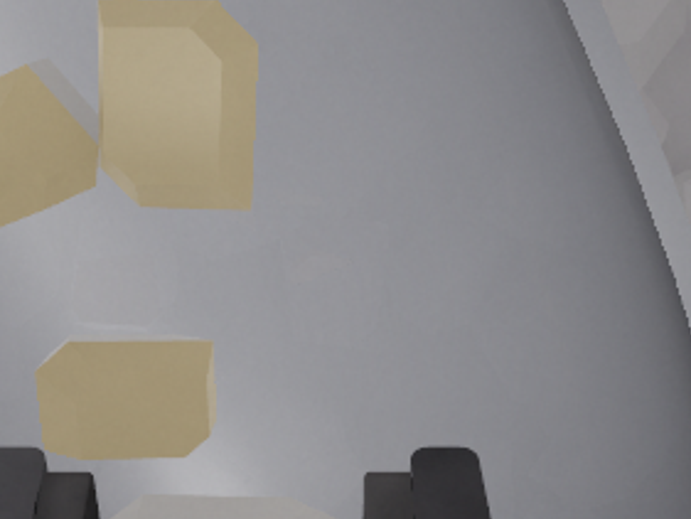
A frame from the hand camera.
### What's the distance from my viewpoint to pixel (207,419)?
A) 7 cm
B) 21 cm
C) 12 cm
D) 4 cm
C

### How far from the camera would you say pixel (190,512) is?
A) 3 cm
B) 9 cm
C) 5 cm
B

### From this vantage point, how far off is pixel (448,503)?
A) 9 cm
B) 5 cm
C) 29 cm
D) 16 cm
A

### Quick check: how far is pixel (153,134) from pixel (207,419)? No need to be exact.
3 cm

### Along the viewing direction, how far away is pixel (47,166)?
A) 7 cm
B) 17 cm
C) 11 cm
C

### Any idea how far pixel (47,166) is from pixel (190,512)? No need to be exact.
3 cm

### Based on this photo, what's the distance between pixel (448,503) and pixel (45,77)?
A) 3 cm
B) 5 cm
B

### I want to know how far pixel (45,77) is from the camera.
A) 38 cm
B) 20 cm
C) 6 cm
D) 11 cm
D

